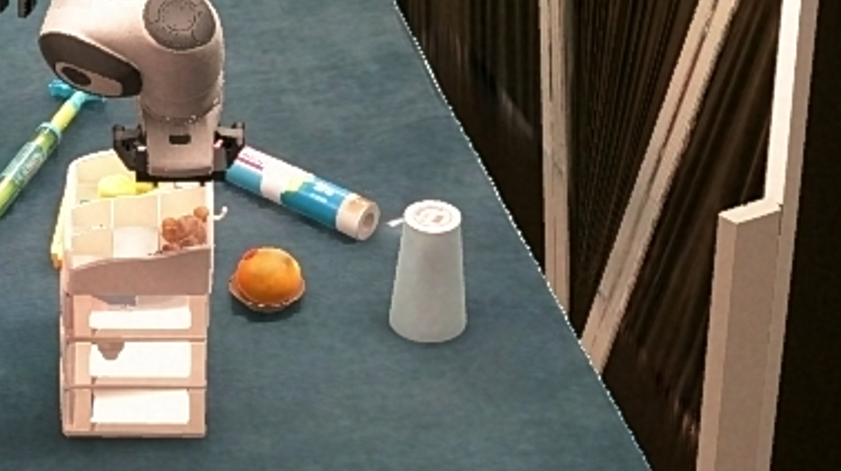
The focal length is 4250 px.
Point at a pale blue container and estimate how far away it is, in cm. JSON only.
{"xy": [434, 254], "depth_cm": 456.7}
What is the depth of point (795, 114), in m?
3.986
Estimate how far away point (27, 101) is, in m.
5.056
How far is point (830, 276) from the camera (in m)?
4.273
